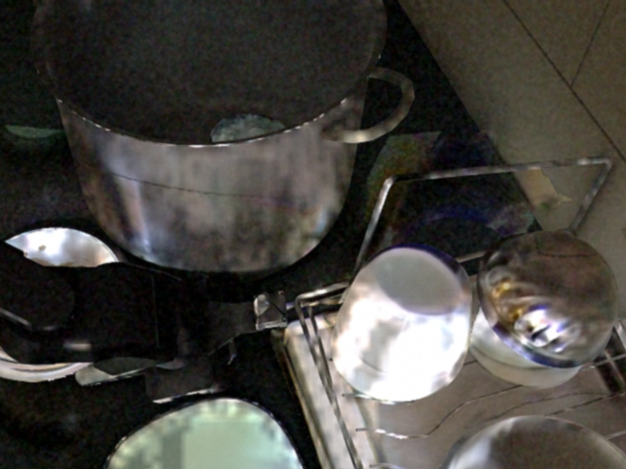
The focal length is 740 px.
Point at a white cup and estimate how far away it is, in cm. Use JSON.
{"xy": [410, 349], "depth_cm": 60.6}
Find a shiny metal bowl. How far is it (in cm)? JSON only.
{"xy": [553, 280], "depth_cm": 60.2}
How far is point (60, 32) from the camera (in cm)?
70.2
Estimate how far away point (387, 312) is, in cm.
59.8
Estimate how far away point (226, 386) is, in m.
0.620
